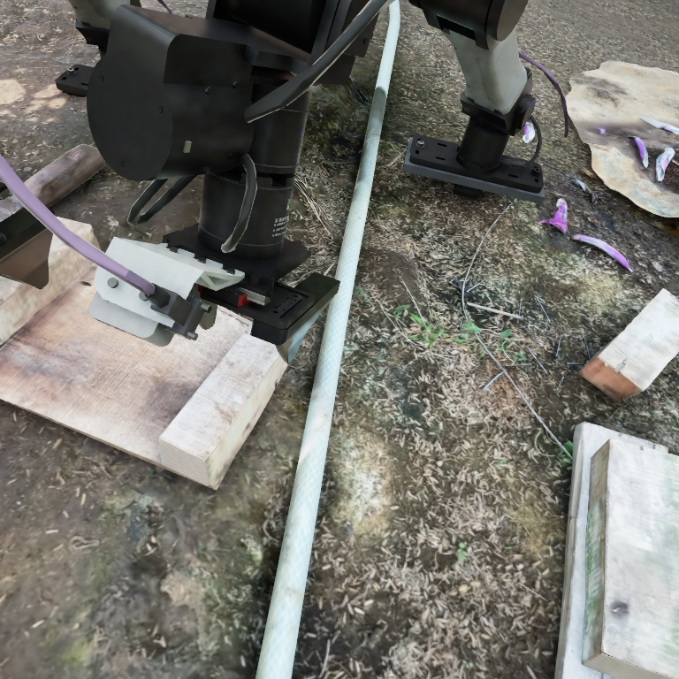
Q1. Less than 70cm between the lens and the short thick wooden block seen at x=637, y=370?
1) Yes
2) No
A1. 1

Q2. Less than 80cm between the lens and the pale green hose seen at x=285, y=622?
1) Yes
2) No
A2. 1

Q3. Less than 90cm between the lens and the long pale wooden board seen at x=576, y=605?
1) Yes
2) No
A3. 1

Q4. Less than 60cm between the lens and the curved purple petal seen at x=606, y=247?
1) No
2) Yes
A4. 1

